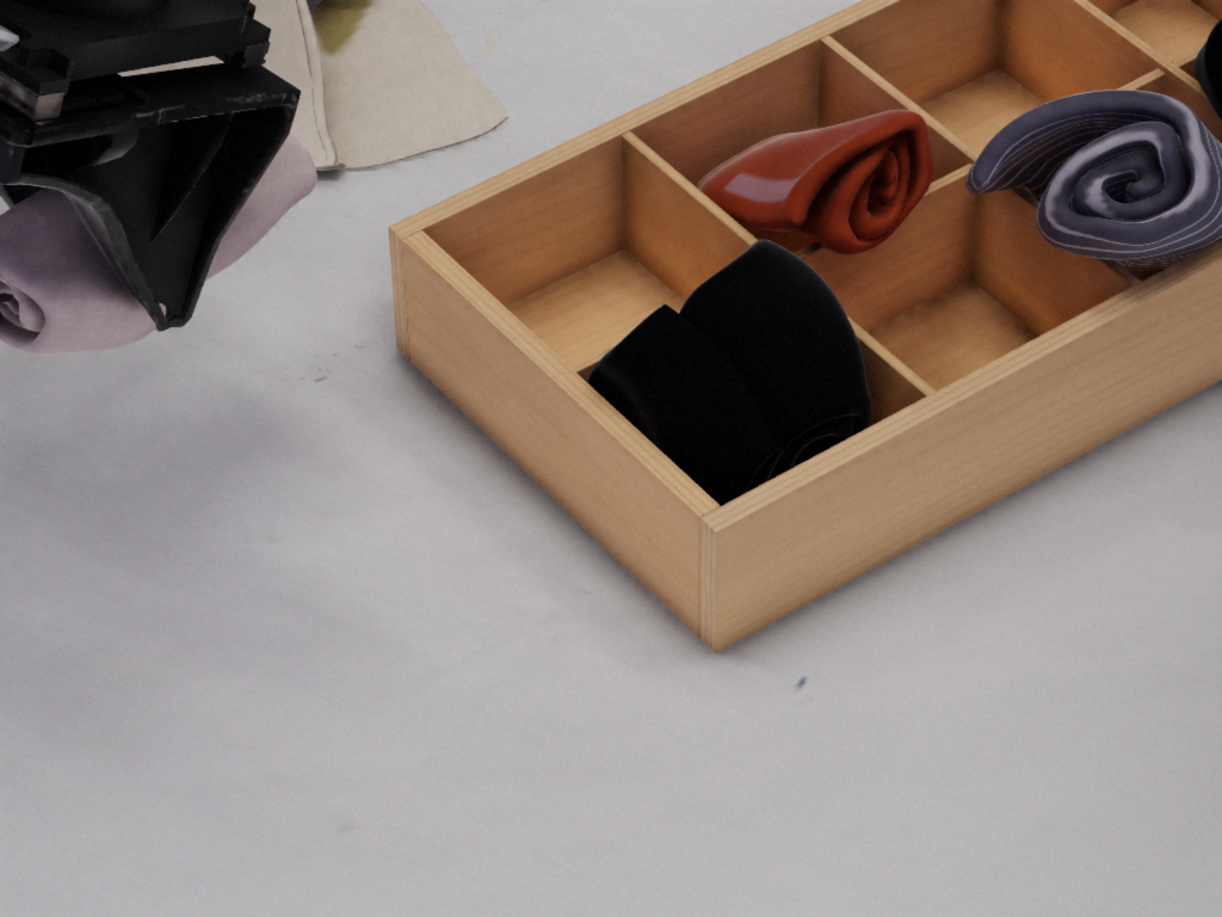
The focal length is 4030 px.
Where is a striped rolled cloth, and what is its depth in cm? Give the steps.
Position in the image: (1087, 171)
Opposite edges: (1093, 90), (1093, 257)
Apparent size = 257 - 90 = 167 px
Physical size ≈ 4.7 cm
Distance from the camera = focal length · physical size / apparent size = 4030 · 4.7 / 167 = 113.4 cm
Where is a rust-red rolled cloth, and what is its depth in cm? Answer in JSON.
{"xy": [838, 170], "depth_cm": 114.6}
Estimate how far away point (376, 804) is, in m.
1.06
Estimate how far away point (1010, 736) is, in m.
1.08
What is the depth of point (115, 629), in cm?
111.4
